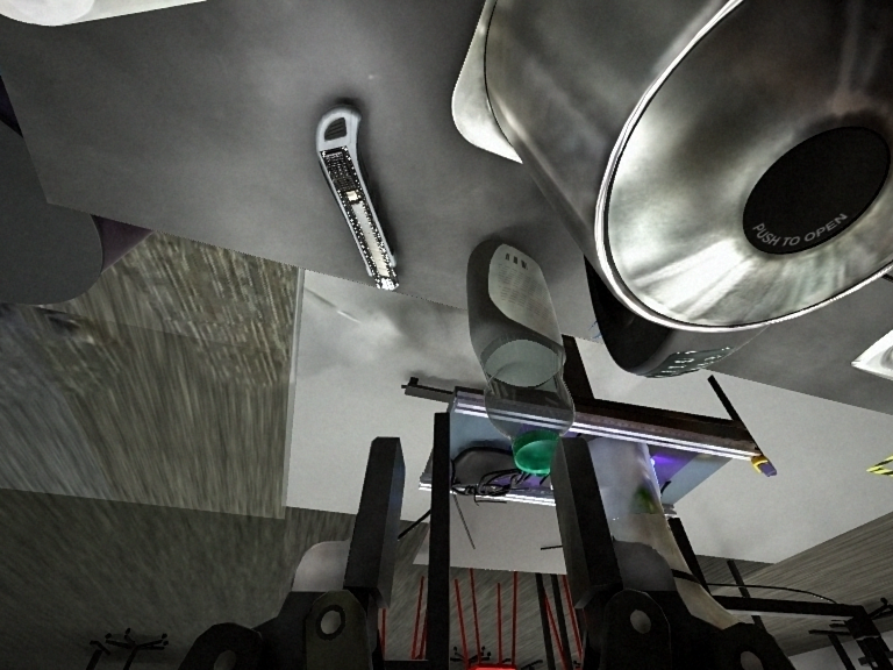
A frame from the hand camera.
end effector to the safety knife axial (m) = 0.262
the safety knife horizontal side vs hand = left
fingertip-to-pixel (614, 139) lateral offset (m; positive means left) = -0.036
pixel (236, 173) forward offset from the jaw tips along the gripper's axis (m) = 0.278
pixel (350, 252) distance from fingertips (m) = 0.319
forward end effector travel left to pixel (614, 139) (m) = 0.052
